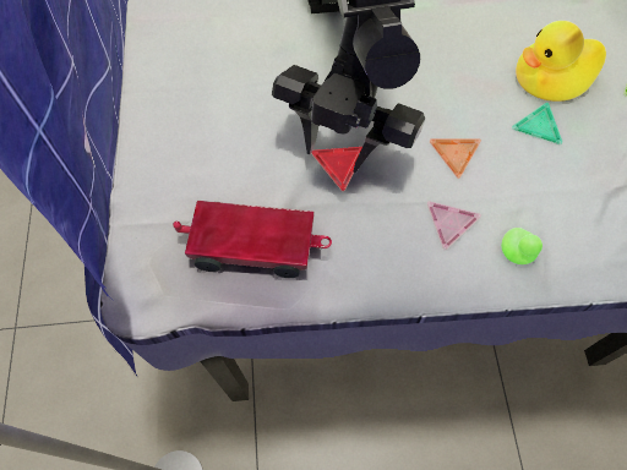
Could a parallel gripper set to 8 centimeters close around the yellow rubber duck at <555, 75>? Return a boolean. false
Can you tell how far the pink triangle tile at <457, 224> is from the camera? 77 centimeters
